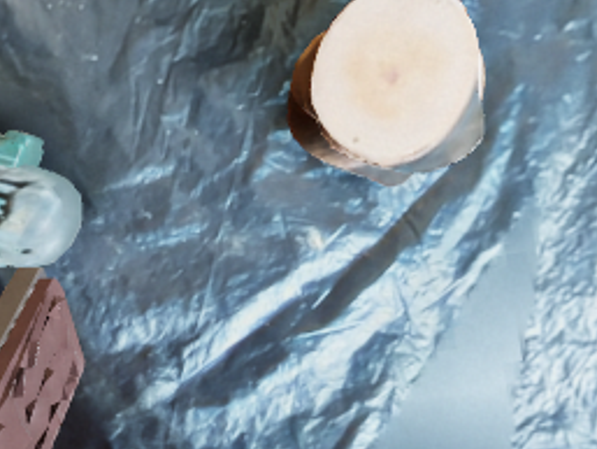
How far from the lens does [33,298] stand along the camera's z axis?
10.8cm

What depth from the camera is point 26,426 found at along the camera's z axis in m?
0.10

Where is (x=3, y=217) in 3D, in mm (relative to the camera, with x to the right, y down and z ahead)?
(-137, -7, 371)

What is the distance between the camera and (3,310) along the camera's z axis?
0.11m

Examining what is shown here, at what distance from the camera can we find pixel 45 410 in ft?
0.36

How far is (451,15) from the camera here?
0.33 meters

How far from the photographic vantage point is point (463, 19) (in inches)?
12.89

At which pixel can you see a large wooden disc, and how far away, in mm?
[426, 82], 334 mm

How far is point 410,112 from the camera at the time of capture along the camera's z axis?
1.104 feet

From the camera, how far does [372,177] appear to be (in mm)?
378

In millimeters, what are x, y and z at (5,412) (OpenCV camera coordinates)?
(-35, 22, 99)
